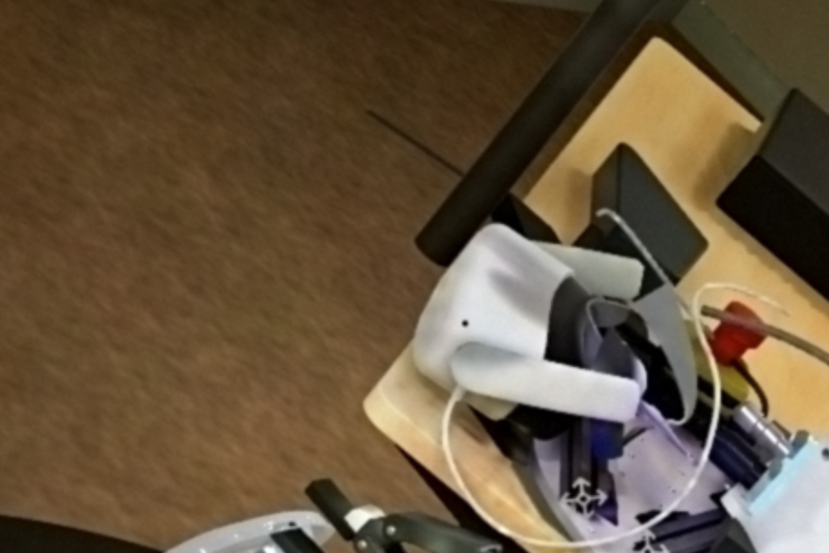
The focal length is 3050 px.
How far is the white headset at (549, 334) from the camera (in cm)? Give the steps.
Actual span ≈ 20.9 cm
Edges: (415, 331), (689, 338)
Apparent span = √((689 − 415)² + (338 − 331)²) = 274 px
Distance from the camera = focal length × actual span ÷ apparent span = 3050 × 20.9 ÷ 274 = 232.6 cm
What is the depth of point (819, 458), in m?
2.187
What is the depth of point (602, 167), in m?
2.701
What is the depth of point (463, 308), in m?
2.117
